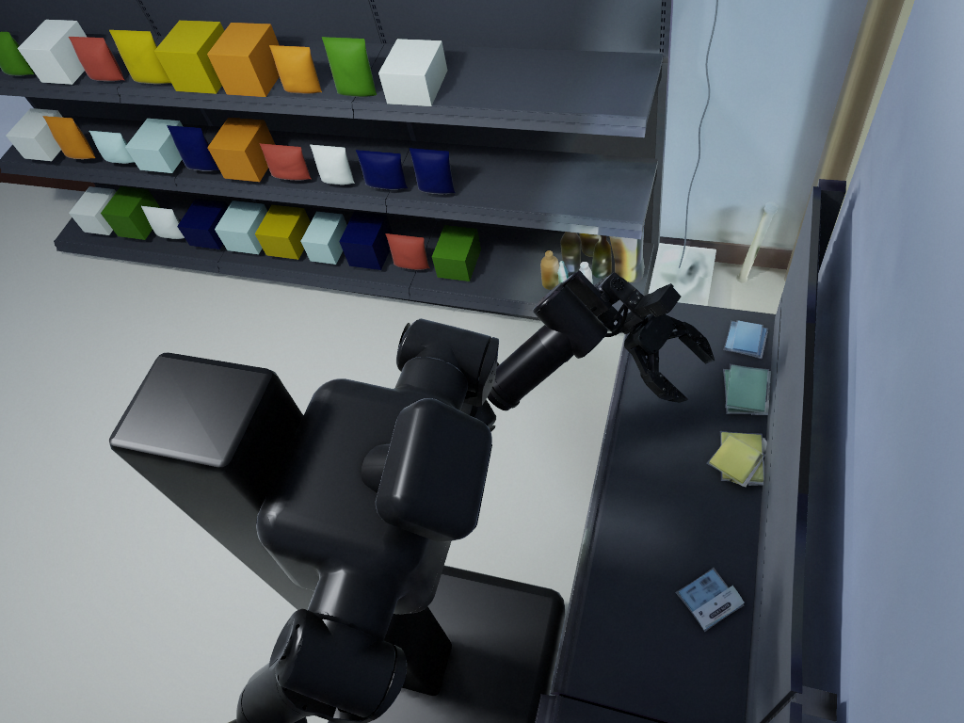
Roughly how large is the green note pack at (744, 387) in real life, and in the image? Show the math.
Actual size ≈ 8.6 cm
Edge pixels: (727, 385), (769, 392)
Size in the image = √((769 − 727)² + (392 − 385)²) = 43 px
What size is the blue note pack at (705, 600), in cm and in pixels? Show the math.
Actual size ≈ 8.4 cm
Edge pixels: (690, 611), (728, 586)
Size in the image = √((728 − 690)² + (611 − 586)²) = 45 px
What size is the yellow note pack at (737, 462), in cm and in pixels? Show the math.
Actual size ≈ 8.1 cm
Edge pixels: (717, 449), (754, 472)
Size in the image = √((754 − 717)² + (472 − 449)²) = 44 px
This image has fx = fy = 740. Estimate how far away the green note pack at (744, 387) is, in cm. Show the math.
Distance from the camera = focal length × actual size ÷ size in the image = 740 × 8.6 ÷ 43 = 148.0 cm
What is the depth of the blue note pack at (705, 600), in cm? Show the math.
Distance from the camera = focal length × actual size ÷ size in the image = 740 × 8.4 ÷ 45 = 138.1 cm
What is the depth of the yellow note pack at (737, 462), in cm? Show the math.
Distance from the camera = focal length × actual size ÷ size in the image = 740 × 8.1 ÷ 44 = 136.2 cm
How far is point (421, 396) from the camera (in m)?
1.009
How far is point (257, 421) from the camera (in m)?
0.923
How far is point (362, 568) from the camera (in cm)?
88.7
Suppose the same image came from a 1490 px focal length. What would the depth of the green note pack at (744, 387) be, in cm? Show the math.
Distance from the camera = focal length × actual size ÷ size in the image = 1490 × 8.6 ÷ 43 = 298.0 cm
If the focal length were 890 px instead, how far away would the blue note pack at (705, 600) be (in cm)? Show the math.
Distance from the camera = focal length × actual size ÷ size in the image = 890 × 8.4 ÷ 45 = 166.1 cm
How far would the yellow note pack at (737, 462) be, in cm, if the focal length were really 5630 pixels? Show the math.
Distance from the camera = focal length × actual size ÷ size in the image = 5630 × 8.1 ÷ 44 = 1036.4 cm
